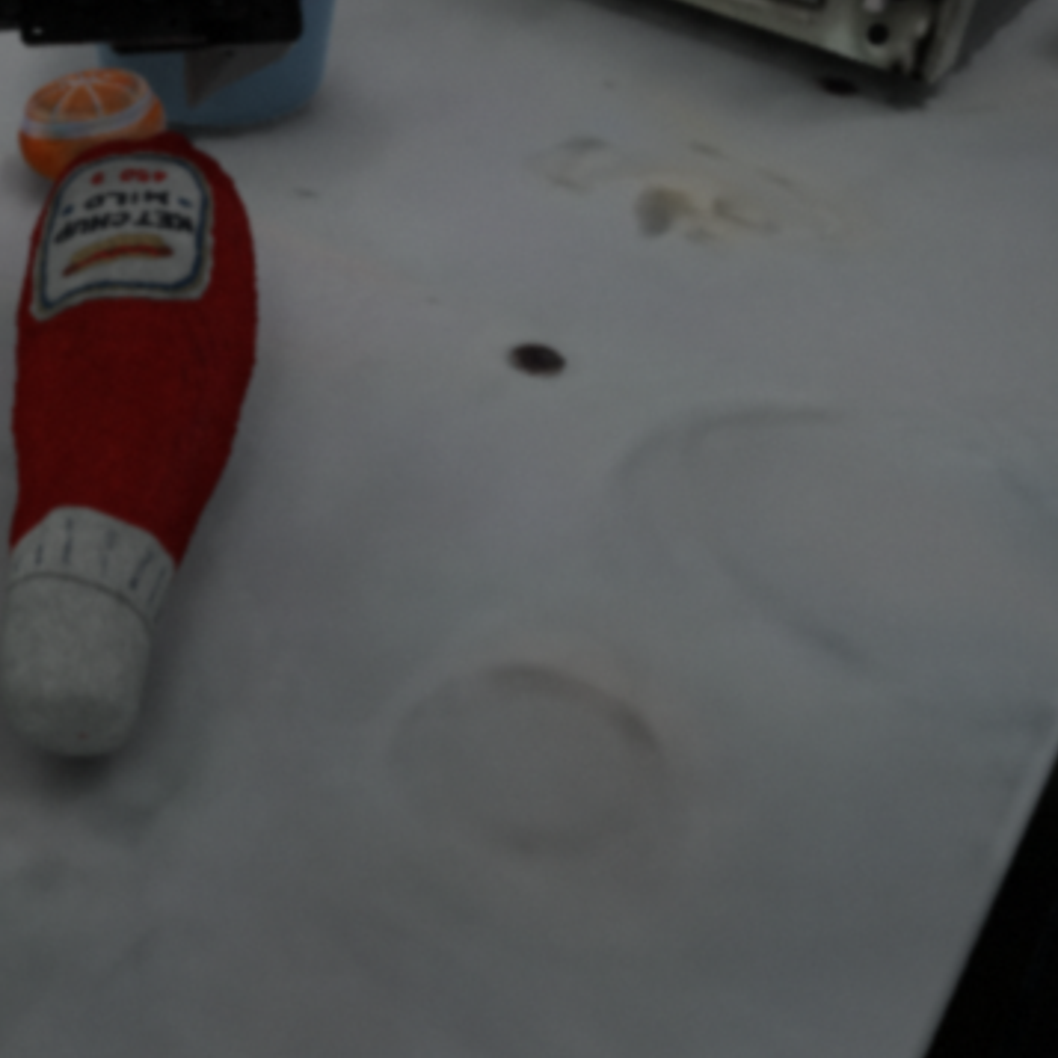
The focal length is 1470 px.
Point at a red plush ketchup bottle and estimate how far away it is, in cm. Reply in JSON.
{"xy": [111, 529], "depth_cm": 38.1}
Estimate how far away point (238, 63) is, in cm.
47.8
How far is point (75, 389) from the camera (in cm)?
40.8
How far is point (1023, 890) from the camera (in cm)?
107.2
